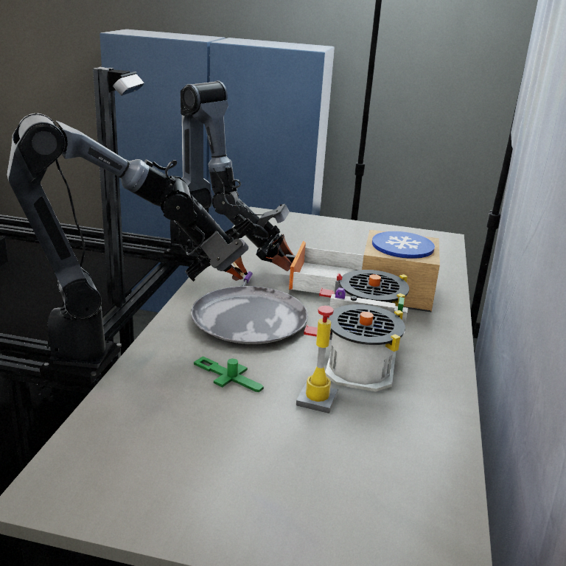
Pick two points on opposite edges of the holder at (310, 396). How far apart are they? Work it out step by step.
True span ≈ 6.4 cm
Opposite edges: (302, 388), (336, 397)
Span in the image = sqrt((336 - 302)^2 + (397 - 388)^2) = 35 px
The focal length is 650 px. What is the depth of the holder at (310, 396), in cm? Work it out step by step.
Distance from the camera = focal length * true span / span in the image = 650 * 6.4 / 35 = 118.9 cm
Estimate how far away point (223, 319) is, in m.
1.429
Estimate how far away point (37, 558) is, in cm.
94.8
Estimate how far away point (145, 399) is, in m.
1.151
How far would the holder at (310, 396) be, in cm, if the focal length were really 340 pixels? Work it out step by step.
Distance from the camera = focal length * true span / span in the image = 340 * 6.4 / 35 = 62.2 cm
